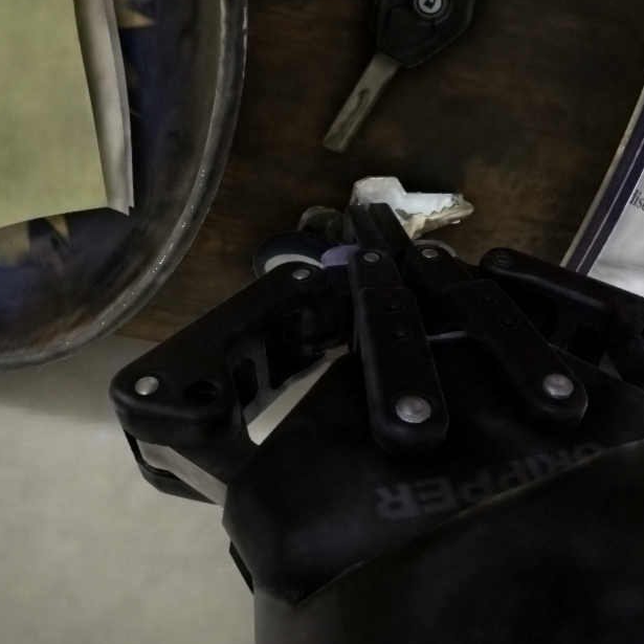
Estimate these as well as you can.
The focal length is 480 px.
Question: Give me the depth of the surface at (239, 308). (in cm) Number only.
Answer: 10

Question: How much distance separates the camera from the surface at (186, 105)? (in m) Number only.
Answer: 0.12

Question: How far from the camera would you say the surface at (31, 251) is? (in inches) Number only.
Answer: 7

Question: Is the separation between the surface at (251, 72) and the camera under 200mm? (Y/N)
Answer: Y

